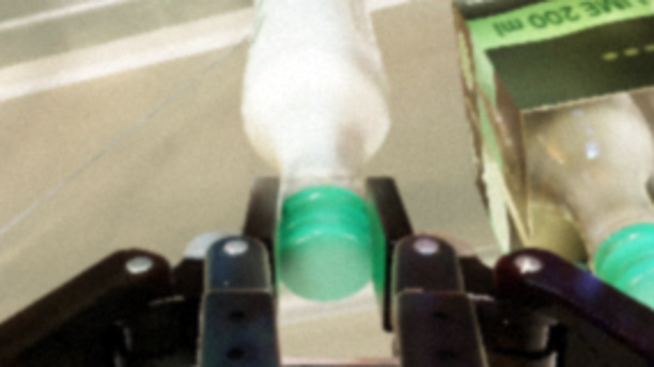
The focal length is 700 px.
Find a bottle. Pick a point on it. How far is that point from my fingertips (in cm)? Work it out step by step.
Where the fingertips would meet: at (323, 210), depth ~ 18.4 cm
Bottle: at (320, 14), depth ~ 23.3 cm
Ahead = object depth - fingertip depth = 23.3 - 18.4 = 4.9 cm
Right of the fingertips ~ 0.0 cm
Down from the fingertips ~ -5.6 cm
Distance = sqrt(ahead**2 + right**2 + down**2) = sqrt(4.9**2 + 0.0**2 + (-5.6)**2) = 7.4 cm
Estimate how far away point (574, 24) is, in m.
0.265
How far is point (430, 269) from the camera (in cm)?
12.9
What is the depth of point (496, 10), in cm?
29.4
